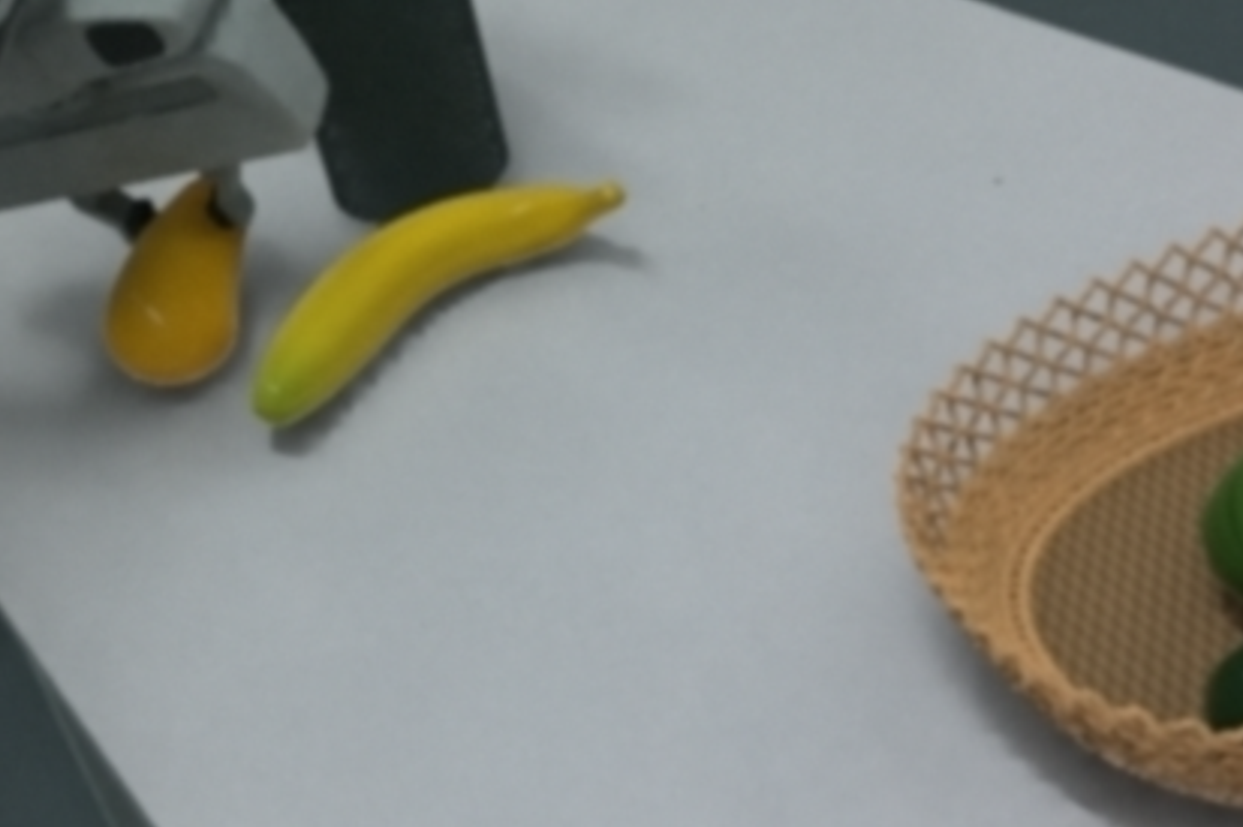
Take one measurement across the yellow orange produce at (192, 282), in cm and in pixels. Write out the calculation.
Actual span ≈ 5.6 cm
Endpoints: (117, 270), (237, 290)
Apparent span = √((237 − 117)² + (290 − 270)²) = 122 px
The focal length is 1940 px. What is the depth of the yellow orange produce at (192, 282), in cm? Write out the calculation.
Distance from the camera = focal length × actual span ÷ apparent span = 1940 × 5.6 ÷ 122 = 89.0 cm
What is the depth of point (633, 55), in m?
1.062
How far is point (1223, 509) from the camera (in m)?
0.613
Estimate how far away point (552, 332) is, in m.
0.865
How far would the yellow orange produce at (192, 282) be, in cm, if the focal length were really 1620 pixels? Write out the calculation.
Distance from the camera = focal length × actual span ÷ apparent span = 1620 × 5.6 ÷ 122 = 74.4 cm
